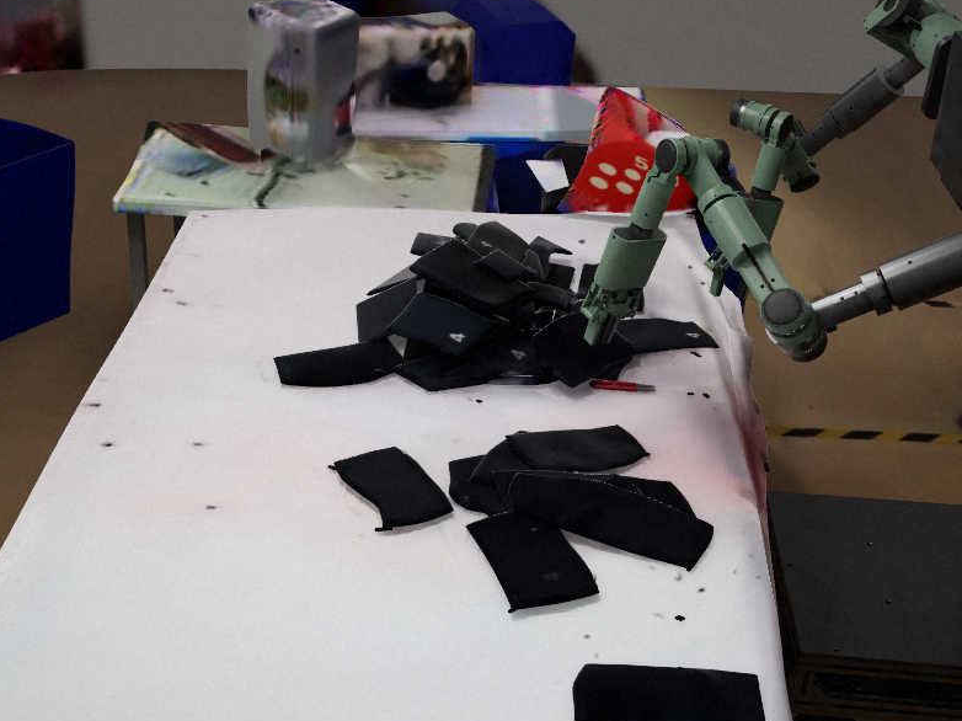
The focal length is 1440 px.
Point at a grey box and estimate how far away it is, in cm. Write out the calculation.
Position in the image: (283, 112)
Edges: (247, 80), (355, 82)
Size in pixels = √((355 − 247)² + (82 − 80)²) = 108 px
Real size ≈ 29.7 cm
Depth = focal length × real size / size in pixels = 1440 × 29.7 / 108 = 396.0 cm
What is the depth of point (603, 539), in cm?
221.2
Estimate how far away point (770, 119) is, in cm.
265.9
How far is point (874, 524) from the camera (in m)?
2.876
